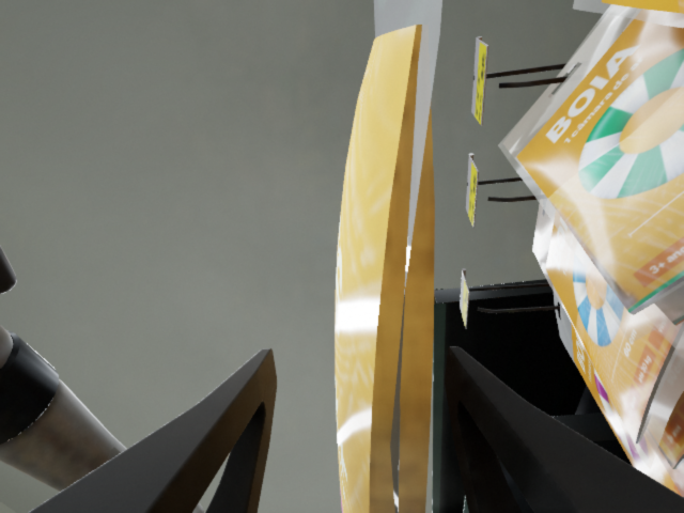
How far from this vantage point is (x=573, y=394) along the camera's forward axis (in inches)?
45.30

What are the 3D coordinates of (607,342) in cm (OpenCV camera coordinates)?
(22.0, 7.1, 32.4)

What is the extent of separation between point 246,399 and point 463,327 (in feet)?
3.160

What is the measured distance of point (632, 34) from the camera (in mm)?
323

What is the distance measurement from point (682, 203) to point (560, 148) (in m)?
0.141

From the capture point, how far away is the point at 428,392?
0.224 feet

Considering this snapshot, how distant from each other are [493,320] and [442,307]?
5.51 inches

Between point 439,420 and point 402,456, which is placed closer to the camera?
point 402,456

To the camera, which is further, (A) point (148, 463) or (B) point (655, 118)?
(B) point (655, 118)

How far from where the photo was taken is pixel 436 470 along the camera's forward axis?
1420 mm

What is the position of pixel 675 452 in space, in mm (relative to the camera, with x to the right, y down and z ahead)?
(252, 148, 295)

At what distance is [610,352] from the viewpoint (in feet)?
1.049

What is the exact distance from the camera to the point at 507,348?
103.0cm

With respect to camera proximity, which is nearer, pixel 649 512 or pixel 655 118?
pixel 649 512

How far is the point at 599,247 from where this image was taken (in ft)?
0.836

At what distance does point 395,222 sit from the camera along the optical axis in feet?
0.174

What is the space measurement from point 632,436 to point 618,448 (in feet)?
1.564
